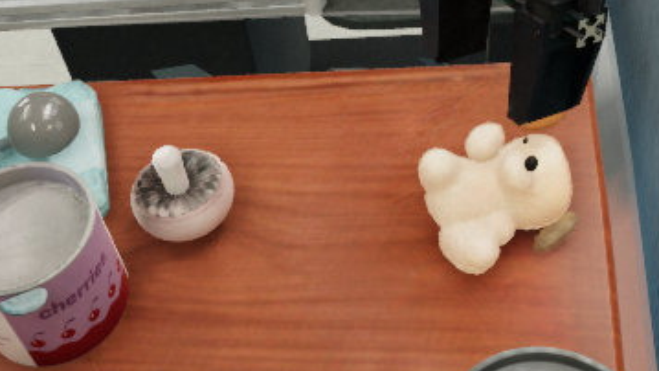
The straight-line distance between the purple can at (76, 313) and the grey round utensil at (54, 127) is 11 cm.
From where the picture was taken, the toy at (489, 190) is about 40 cm away.
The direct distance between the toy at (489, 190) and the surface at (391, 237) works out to 5 cm.
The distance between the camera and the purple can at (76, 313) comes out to 38 cm.
